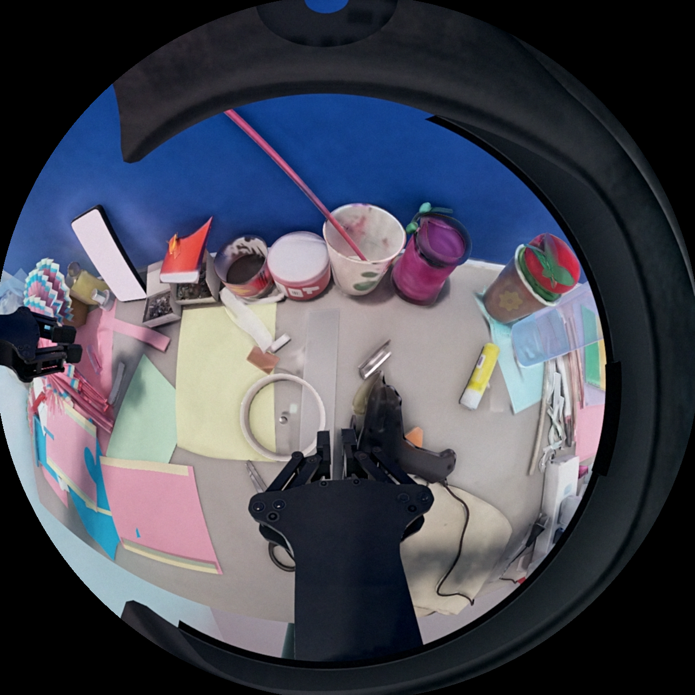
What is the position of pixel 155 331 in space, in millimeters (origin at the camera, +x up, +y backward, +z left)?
(21, -246, 248)

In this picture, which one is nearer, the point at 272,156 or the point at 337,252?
the point at 272,156

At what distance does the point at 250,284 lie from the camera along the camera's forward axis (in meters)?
0.233

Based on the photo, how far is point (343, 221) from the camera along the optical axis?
0.225 meters

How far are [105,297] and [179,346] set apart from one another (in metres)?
0.186

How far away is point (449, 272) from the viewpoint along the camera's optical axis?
0.716ft

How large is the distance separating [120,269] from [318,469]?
331 millimetres

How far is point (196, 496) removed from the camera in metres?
0.205

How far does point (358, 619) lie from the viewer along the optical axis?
4.5 centimetres

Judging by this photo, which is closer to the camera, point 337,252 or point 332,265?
point 337,252

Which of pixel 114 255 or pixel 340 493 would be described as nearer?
pixel 340 493

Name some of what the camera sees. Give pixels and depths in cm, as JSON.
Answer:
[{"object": "red stick", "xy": [320, 204], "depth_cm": 18.1}, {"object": "phone", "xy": [112, 266], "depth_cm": 19.7}, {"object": "pink sheet", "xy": [149, 495], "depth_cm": 19.6}, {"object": "black glue gun", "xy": [420, 465], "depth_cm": 21.9}, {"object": "small open cup", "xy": [248, 260], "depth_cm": 26.6}, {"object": "red ornament", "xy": [561, 260], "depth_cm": 15.6}]

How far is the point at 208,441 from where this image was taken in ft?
0.730

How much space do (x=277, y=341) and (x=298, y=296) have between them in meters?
0.054

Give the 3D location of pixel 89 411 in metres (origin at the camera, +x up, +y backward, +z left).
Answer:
(-0.088, -0.192, 0.356)

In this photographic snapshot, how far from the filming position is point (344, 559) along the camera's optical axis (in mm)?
70

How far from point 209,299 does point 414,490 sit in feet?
0.924

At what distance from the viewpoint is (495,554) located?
197mm
